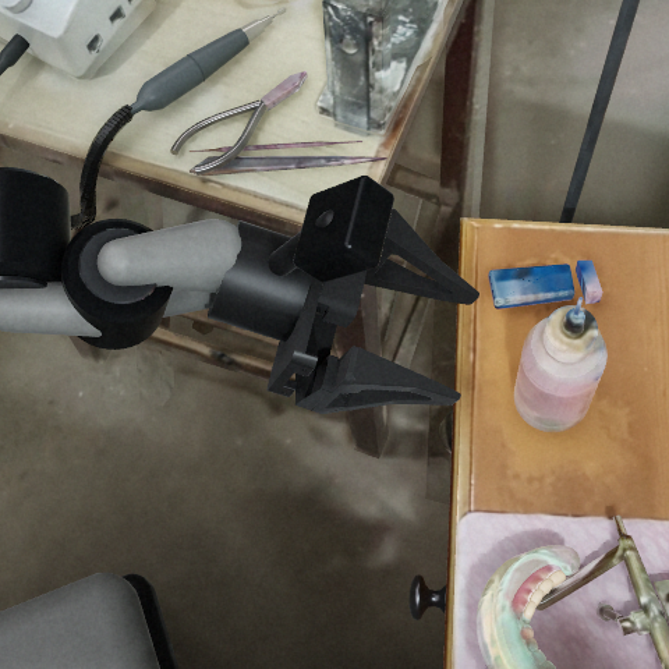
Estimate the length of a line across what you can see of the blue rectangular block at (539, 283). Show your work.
Real size ≈ 5.2 cm
Endpoints: (490, 290), (572, 279)
Apparent size = √((572 - 490)² + (290 - 279)²) = 83 px
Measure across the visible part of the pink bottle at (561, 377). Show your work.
Real size ≈ 4.4 cm
Endpoints: (518, 365), (596, 387)
Apparent size = √((596 - 518)² + (387 - 365)²) = 81 px
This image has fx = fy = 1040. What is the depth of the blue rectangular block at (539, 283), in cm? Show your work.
Depth = focal length × real size / apparent size = 1040 × 5.2 / 83 = 65.2 cm
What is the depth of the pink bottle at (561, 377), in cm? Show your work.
Depth = focal length × real size / apparent size = 1040 × 4.4 / 81 = 56.5 cm
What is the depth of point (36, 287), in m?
0.53
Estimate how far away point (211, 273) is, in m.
0.54
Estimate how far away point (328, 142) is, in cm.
86.8
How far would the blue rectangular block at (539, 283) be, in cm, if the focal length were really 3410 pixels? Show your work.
Depth = focal length × real size / apparent size = 3410 × 5.2 / 83 = 213.6 cm
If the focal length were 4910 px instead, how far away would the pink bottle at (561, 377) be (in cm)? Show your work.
Depth = focal length × real size / apparent size = 4910 × 4.4 / 81 = 266.7 cm
